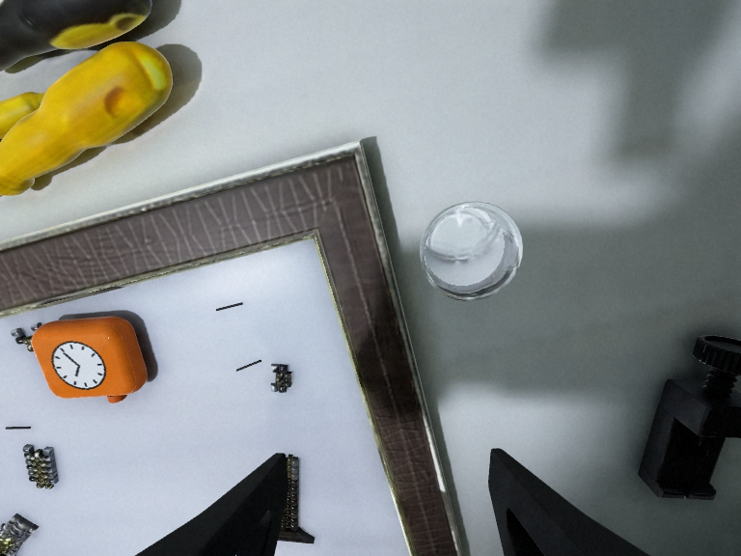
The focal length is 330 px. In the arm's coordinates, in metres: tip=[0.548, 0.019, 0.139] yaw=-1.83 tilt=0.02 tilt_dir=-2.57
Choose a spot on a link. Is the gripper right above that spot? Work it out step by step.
Link: at (285, 378)
Going straight down, the gripper lands at: (385, 383)
Error right in the image ~ -0.045 m
Error up in the image ~ 0.002 m
Image right, in the arm's axes = (cos(yaw), sin(yaw)) = (cos(-1.83), sin(-1.83)) = (-0.256, -0.967)
Image up, in the arm's axes = (-sin(yaw), cos(yaw)) = (0.967, -0.256)
Move = error right * image right + error up * image up = -0.045 * (-0.256, -0.967) + 0.002 * (0.967, -0.256) = (0.013, 0.043) m
New position = tip + move = (0.548, 0.019) + (0.013, 0.043) = (0.561, 0.062) m
Distance to move = sqrt(0.013**2 + 0.043**2) = 0.045 m
Lined up (within 0.02 m)? 0.045 >= 0.02, so no
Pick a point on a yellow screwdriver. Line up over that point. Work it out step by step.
Yellow screwdriver: at (58, 127)
Going straight down, the gripper lands at: (385, 383)
Error right in the image ~ -0.111 m
Error up in the image ~ 0.105 m
Image right, in the arm's axes = (cos(yaw), sin(yaw)) = (cos(-1.83), sin(-1.83)) = (-0.256, -0.967)
Image up, in the arm's axes = (-sin(yaw), cos(yaw)) = (0.967, -0.256)
Move = error right * image right + error up * image up = -0.111 * (-0.256, -0.967) + 0.105 * (0.967, -0.256) = (0.130, 0.080) m
New position = tip + move = (0.548, 0.019) + (0.130, 0.080) = (0.678, 0.099) m
Distance to move = sqrt(0.130**2 + 0.080**2) = 0.153 m
Lined up to begin with (within 0.02 m)? 0.153 >= 0.02, so no
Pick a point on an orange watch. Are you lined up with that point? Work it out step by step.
Orange watch: at (111, 350)
Going straight down, the gripper lands at: (385, 383)
Error right in the image ~ -0.112 m
Error up in the image ~ 0.021 m
Image right, in the arm's axes = (cos(yaw), sin(yaw)) = (cos(-1.83), sin(-1.83)) = (-0.256, -0.967)
Image up, in the arm's axes = (-sin(yaw), cos(yaw)) = (0.967, -0.256)
Move = error right * image right + error up * image up = -0.112 * (-0.256, -0.967) + 0.021 * (0.967, -0.256) = (0.049, 0.103) m
New position = tip + move = (0.548, 0.019) + (0.049, 0.103) = (0.597, 0.122) m
Distance to move = sqrt(0.049**2 + 0.103**2) = 0.114 m
Lined up (within 0.02 m)? 0.114 >= 0.02, so no
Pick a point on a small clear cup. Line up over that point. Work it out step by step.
Small clear cup: at (490, 257)
Going straight down, the gripper lands at: (385, 383)
Error right in the image ~ 0.043 m
Error up in the image ~ 0.055 m
Image right, in the arm's axes = (cos(yaw), sin(yaw)) = (cos(-1.83), sin(-1.83)) = (-0.256, -0.967)
Image up, in the arm's axes = (-sin(yaw), cos(yaw)) = (0.967, -0.256)
Move = error right * image right + error up * image up = 0.043 * (-0.256, -0.967) + 0.055 * (0.967, -0.256) = (0.042, -0.056) m
New position = tip + move = (0.548, 0.019) + (0.042, -0.056) = (0.590, -0.037) m
Distance to move = sqrt(0.042**2 + (-0.056)**2) = 0.070 m
Lined up to begin with (within 0.02 m)? 0.070 >= 0.02, so no
